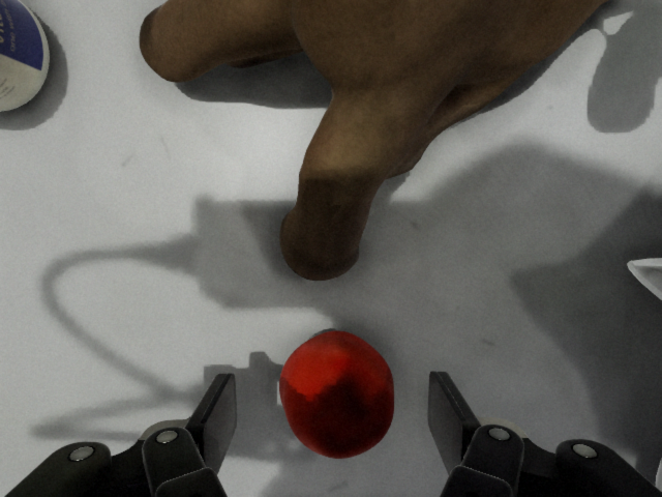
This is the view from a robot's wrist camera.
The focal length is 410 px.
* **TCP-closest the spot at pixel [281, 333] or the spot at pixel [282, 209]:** the spot at pixel [281, 333]
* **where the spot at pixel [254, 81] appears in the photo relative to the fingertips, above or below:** above
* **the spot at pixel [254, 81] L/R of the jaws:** left
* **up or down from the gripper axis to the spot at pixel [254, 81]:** up
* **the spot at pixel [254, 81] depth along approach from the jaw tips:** 3 cm
